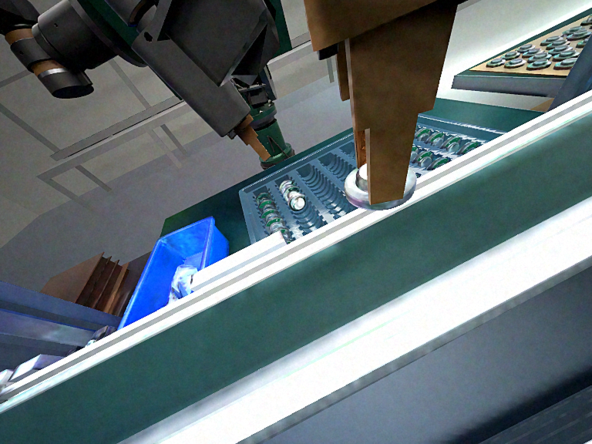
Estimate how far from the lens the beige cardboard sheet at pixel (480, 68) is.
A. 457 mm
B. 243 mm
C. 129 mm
A. 457 mm

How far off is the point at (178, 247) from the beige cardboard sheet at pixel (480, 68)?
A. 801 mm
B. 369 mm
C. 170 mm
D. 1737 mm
A. 801 mm

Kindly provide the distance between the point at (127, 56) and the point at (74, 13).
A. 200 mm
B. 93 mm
B. 93 mm

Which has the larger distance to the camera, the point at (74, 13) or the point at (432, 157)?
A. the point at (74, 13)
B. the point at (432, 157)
A. the point at (74, 13)

